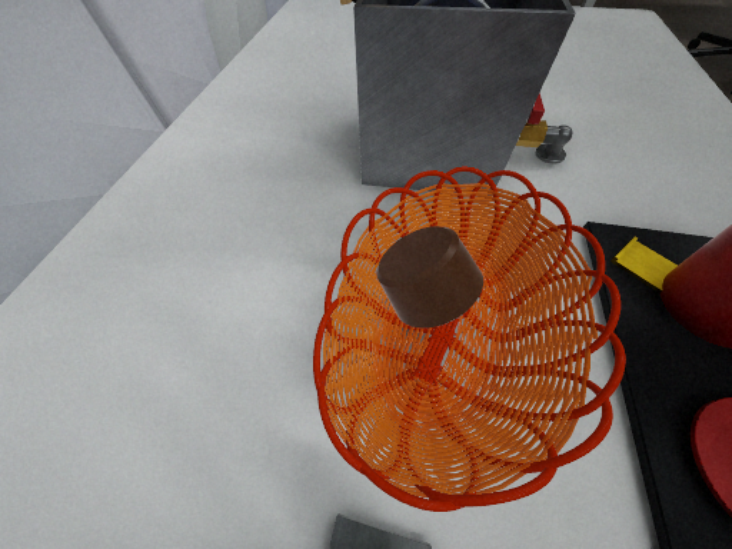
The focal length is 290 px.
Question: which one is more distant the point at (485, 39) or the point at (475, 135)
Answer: The point at (475, 135)

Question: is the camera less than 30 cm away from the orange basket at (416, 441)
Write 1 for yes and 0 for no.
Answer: 1

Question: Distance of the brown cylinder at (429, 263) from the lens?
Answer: 14.2 cm

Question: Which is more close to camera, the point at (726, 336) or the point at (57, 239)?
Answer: The point at (726, 336)

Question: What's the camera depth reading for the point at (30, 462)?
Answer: 15.3 cm

